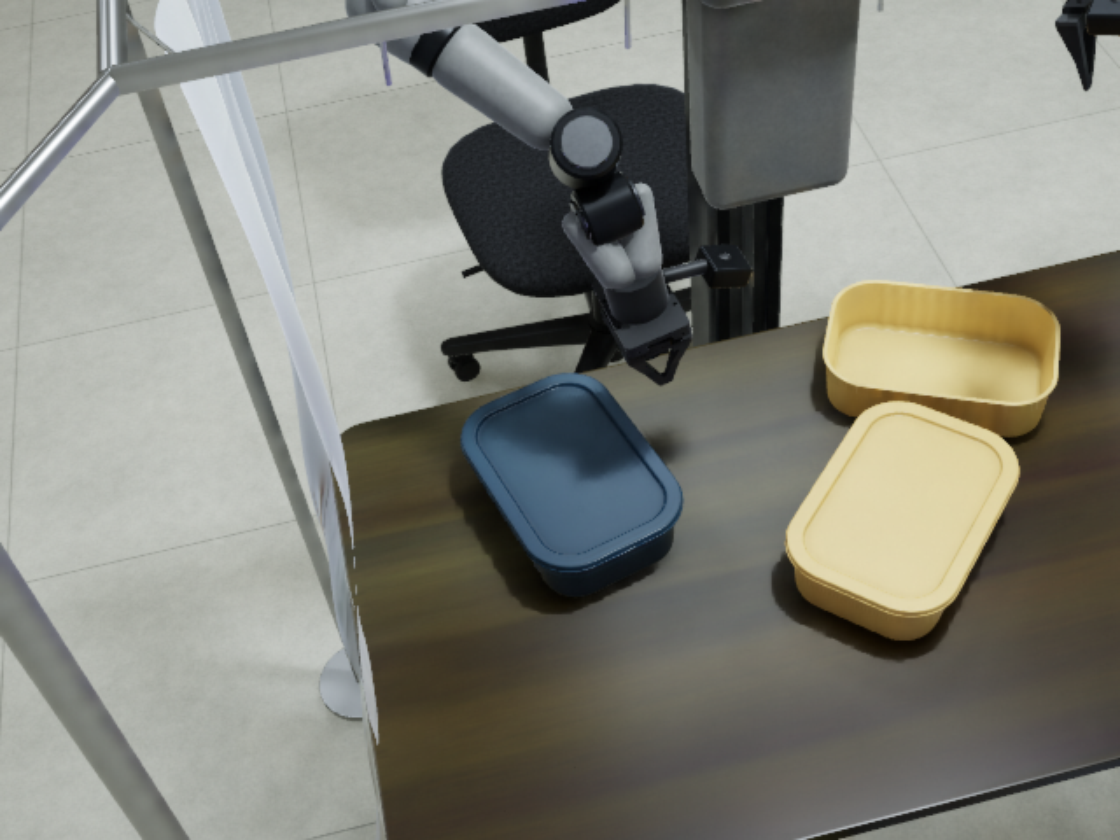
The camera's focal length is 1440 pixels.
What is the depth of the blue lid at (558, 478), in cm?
154.8
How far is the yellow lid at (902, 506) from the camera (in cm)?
142.4
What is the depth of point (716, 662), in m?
1.390
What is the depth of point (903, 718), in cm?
133.3
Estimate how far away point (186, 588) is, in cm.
242.9
